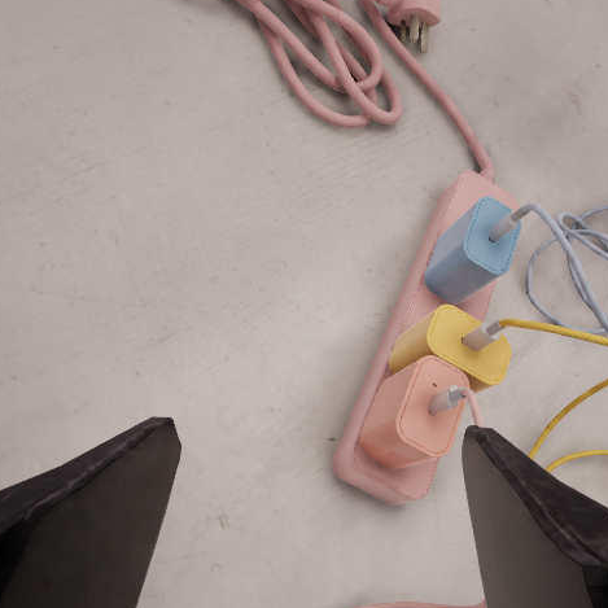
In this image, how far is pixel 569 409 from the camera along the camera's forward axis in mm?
325

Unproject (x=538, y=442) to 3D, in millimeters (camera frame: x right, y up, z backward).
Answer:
(133, -78, -333)

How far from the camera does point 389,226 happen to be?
372 millimetres

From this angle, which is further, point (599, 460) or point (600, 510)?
point (599, 460)

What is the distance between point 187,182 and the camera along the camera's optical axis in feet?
1.124

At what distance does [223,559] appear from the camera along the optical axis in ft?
0.909

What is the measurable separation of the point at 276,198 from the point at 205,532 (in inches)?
7.28

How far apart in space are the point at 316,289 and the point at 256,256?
0.127 ft

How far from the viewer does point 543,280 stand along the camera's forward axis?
0.393 meters

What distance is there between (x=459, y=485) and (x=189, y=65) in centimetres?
29.1

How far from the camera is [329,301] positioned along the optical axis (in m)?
0.341

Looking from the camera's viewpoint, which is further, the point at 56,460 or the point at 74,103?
the point at 74,103

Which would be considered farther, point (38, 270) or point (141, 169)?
point (141, 169)

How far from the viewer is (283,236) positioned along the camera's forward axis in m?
0.348

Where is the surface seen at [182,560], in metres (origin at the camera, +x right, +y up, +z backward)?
(-0.054, -0.115, -0.272)

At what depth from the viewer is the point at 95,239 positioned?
0.315m

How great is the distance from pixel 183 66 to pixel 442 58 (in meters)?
0.191
